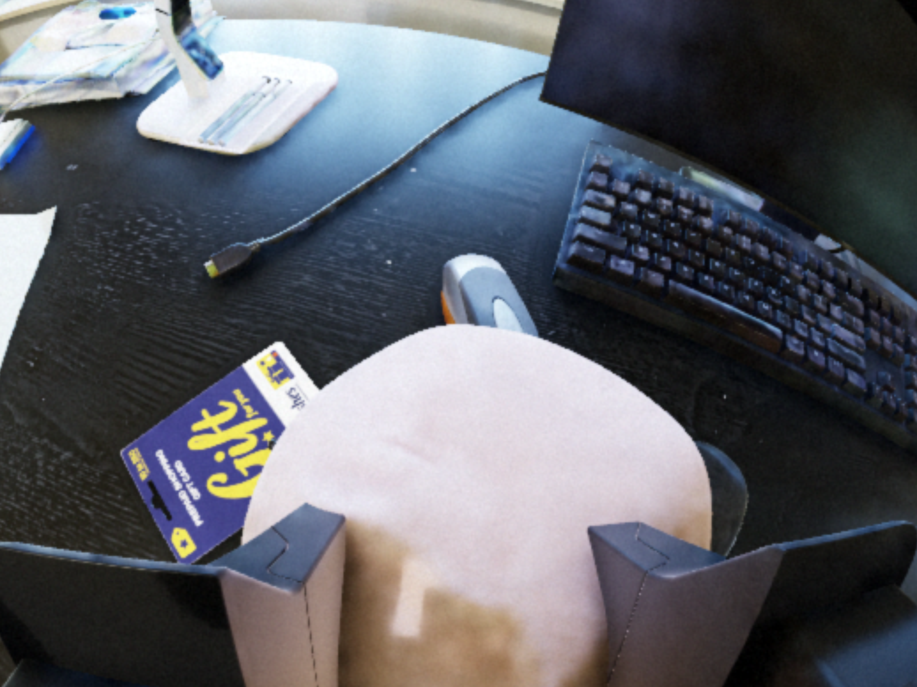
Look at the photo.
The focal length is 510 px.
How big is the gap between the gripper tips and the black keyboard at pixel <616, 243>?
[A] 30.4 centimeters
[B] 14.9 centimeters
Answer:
A
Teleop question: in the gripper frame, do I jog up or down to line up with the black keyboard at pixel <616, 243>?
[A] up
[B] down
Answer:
A
